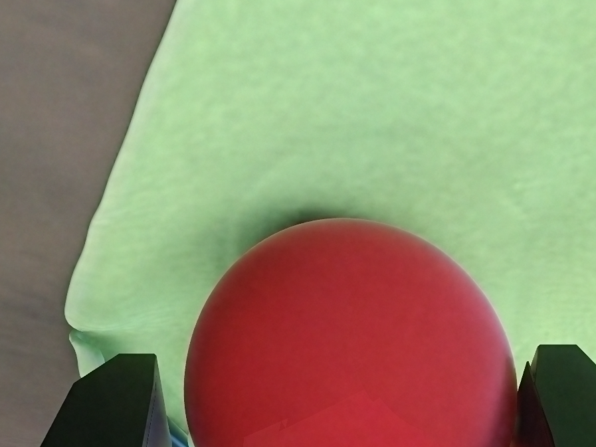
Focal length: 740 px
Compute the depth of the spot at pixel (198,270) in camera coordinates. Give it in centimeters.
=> It's roughly 13.9 centimeters from the lens.
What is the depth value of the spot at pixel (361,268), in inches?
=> Estimated at 4.1 inches.
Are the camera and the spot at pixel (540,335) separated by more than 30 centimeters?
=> Nope
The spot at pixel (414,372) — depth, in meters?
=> 0.097 meters from the camera.
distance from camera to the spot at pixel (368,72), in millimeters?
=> Close to 110 millimeters.
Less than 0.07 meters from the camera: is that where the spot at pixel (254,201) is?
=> Nope
